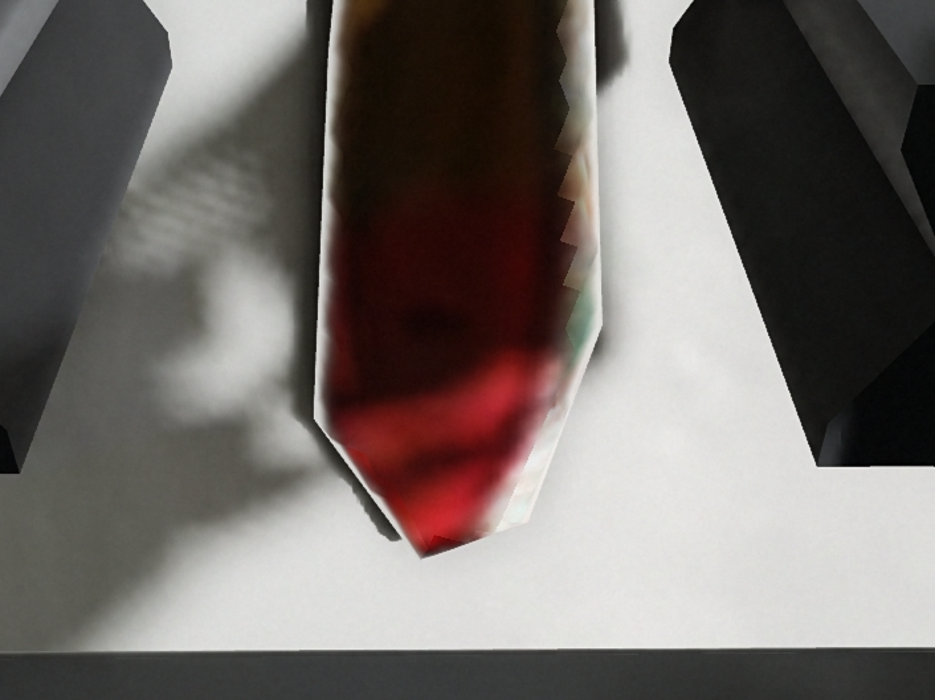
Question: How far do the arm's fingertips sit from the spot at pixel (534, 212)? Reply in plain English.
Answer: The distance from the fingertips to the spot at pixel (534, 212) is 1.2in.

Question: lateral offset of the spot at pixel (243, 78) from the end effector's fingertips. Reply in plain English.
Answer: For the fingers to line up with the spot at pixel (243, 78), the hand should shift 0.7in to the left.

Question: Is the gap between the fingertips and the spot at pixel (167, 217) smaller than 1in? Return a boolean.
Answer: False

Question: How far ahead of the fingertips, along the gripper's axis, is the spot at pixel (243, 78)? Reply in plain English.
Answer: Measured along the approach axis, the fingertips are short of the spot at pixel (243, 78) by 0.8in.

